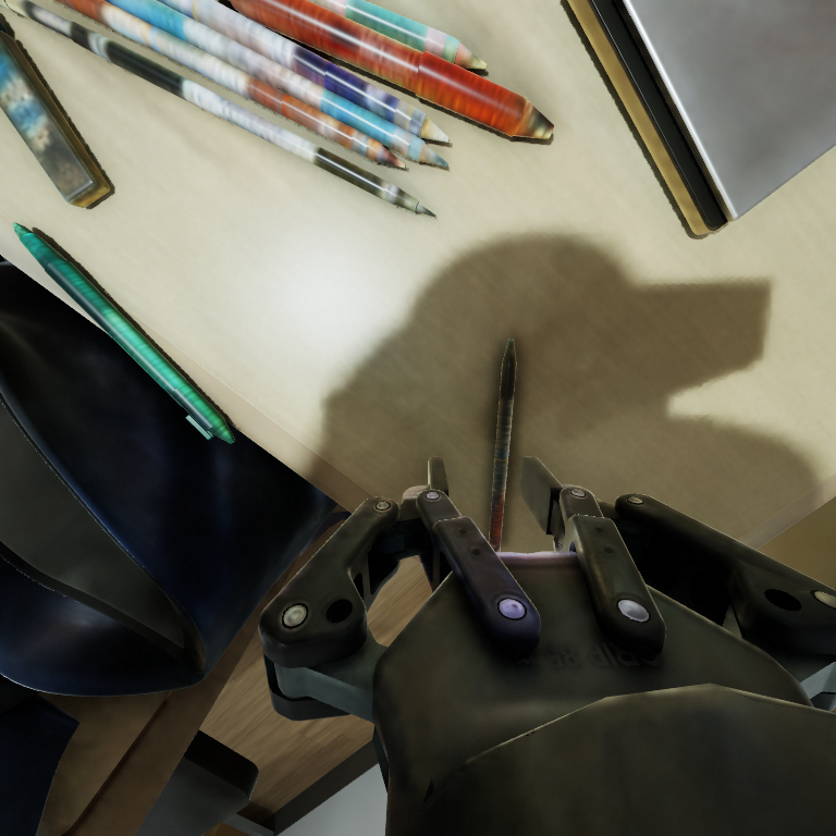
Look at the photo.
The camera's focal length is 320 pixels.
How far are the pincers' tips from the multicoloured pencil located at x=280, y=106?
19.1 cm.

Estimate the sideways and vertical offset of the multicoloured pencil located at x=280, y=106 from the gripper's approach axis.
Left 9.4 cm, then up 16.6 cm.

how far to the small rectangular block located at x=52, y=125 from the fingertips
25.4 cm.

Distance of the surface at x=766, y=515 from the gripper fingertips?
19.0 cm.

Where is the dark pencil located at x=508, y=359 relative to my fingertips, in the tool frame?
Right 1.5 cm, then up 5.6 cm, then forward 1.7 cm.

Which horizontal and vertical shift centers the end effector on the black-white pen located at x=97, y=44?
Left 16.9 cm, then up 18.8 cm.

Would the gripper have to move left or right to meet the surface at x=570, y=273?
Right.

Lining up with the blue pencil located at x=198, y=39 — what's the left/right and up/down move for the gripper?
Left 12.5 cm, then up 18.8 cm.

